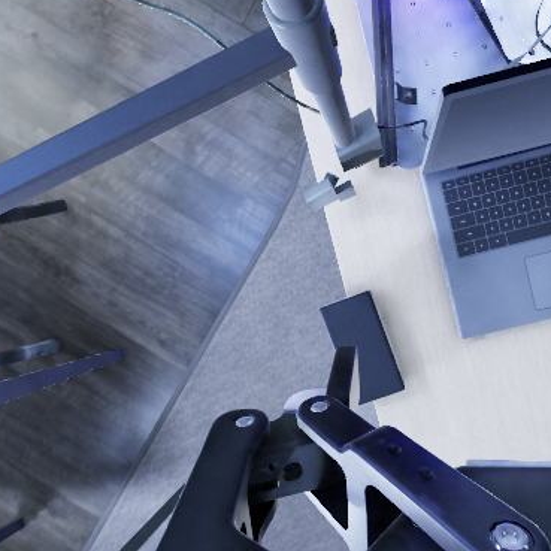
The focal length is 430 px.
Camera distance of the surface at (486, 23) (meters)? Roughly is fine.
0.53

Camera distance of the laptop at pixel (526, 208) (meters)? Roughly is fine.
0.52

Camera distance of the surface at (423, 176) (meters)? Roughly is fine.
0.56

Camera distance of the surface at (311, 239) (meters)? Roughly is fine.
1.37

Camera distance of the surface at (153, 350) (meters)? Roughly is fine.
1.54

Camera distance of the surface at (424, 236) (meters)? Roughly is fine.
0.58

